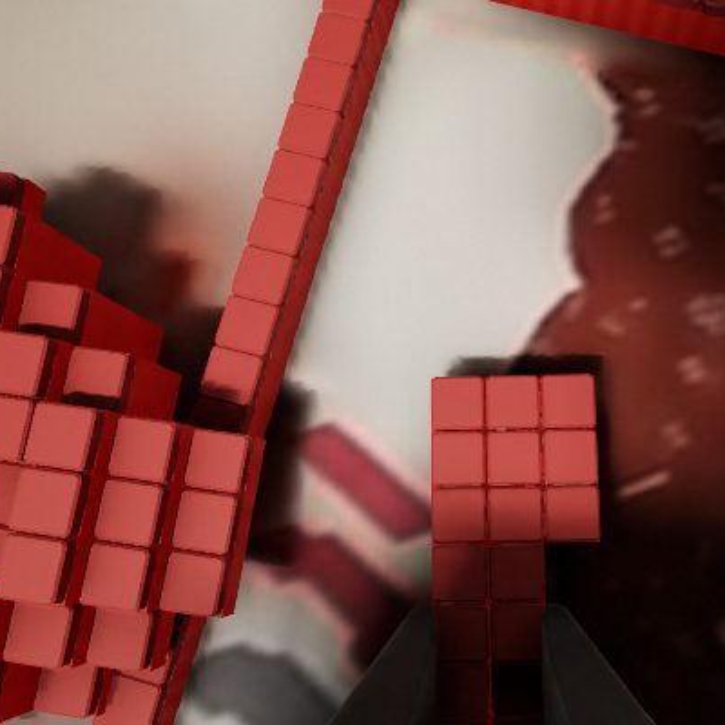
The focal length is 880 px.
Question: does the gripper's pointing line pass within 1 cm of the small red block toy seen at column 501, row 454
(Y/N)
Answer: N

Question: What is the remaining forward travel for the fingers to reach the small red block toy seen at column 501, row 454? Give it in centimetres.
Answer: 0.6 cm

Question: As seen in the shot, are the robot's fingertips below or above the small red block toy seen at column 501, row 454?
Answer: below

